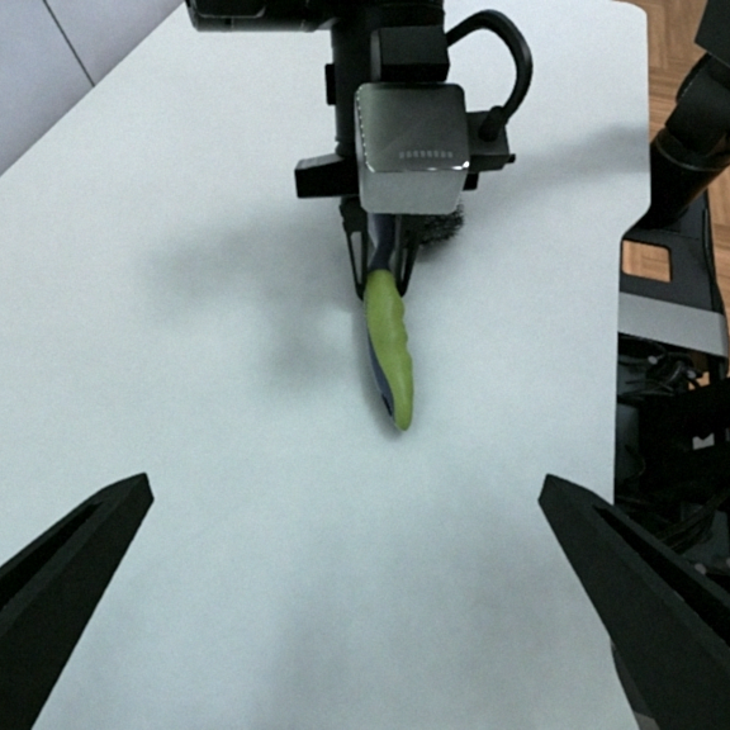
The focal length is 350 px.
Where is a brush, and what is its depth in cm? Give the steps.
Pixel: (387, 333)
Edges: (365, 323), (402, 319)
Apparent size = √((402 - 365)² + (323 - 319)²) = 37 px
Actual size ≈ 2.6 cm
Distance = focal length × actual size / apparent size = 350 × 2.6 / 37 = 24.6 cm
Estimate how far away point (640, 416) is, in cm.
35.2
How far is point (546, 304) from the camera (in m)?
0.281
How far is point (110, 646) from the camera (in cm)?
19.2
